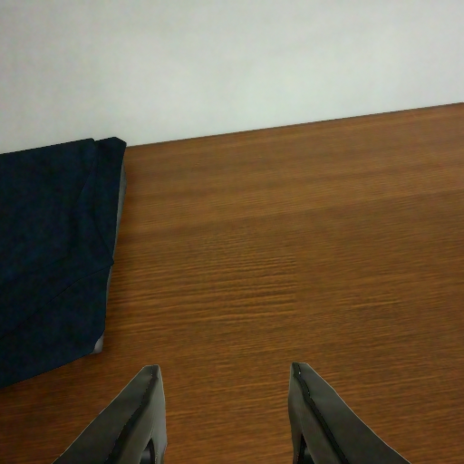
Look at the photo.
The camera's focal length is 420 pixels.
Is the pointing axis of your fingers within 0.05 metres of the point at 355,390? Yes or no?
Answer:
No.
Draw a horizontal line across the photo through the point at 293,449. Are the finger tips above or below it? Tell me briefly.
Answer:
The finger tips appear above the point at 293,449 in the photo.
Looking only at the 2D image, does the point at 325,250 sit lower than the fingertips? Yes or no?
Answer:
No.
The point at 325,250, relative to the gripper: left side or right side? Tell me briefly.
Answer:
Right, judging by the image.
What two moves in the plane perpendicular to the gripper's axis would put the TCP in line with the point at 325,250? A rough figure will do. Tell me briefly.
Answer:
It's 0.07 metres to the right and 0.07 metres down.
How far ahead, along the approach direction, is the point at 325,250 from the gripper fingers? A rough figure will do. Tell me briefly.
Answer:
I'd say 0.20 metres.
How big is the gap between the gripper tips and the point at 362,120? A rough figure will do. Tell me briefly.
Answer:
The gap is 0.41 metres.
